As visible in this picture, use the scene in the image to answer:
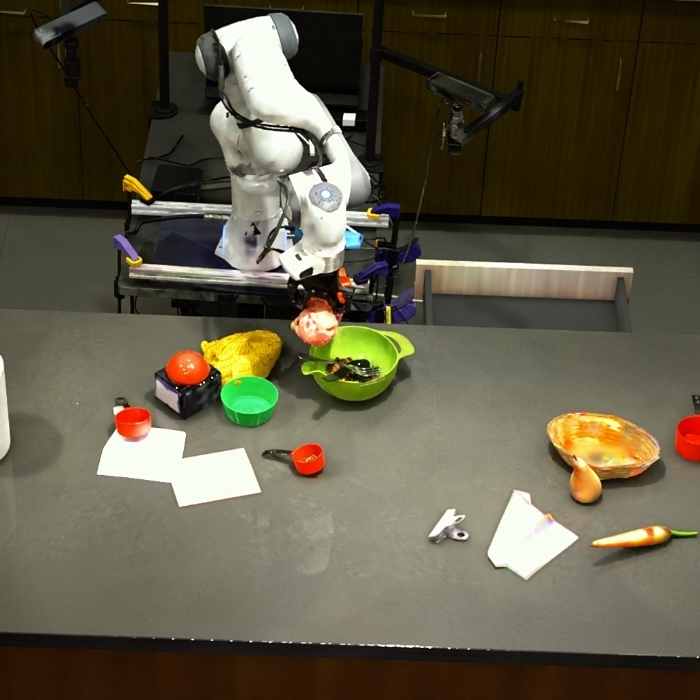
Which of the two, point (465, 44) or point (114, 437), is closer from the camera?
point (114, 437)

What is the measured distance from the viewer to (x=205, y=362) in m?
4.348

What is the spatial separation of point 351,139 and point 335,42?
0.259 metres

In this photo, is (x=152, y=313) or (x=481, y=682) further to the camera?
(x=152, y=313)

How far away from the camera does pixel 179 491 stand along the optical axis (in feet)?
13.734

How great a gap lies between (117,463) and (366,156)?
133.3cm

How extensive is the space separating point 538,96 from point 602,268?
134.0 centimetres

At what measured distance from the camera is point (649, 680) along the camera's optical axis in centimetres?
444.3

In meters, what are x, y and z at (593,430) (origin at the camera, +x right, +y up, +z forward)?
(0.507, -0.167, 4.351)

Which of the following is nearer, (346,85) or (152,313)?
(346,85)

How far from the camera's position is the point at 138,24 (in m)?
5.977

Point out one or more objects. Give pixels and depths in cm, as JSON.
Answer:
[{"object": "white napkin", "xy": [152, 462], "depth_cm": 424.9}, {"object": "green bowl", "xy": [355, 336], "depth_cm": 449.1}, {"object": "wicker basket", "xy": [608, 437], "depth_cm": 435.0}, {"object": "orange carrot", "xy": [626, 541], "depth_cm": 407.5}]

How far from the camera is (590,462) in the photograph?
4.301 metres

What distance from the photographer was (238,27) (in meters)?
4.352

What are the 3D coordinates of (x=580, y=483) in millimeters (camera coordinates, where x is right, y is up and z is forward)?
(460, -267, 4178)

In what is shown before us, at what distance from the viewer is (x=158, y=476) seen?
4.218m

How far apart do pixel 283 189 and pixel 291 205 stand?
0.146 ft

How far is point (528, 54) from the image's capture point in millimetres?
6026
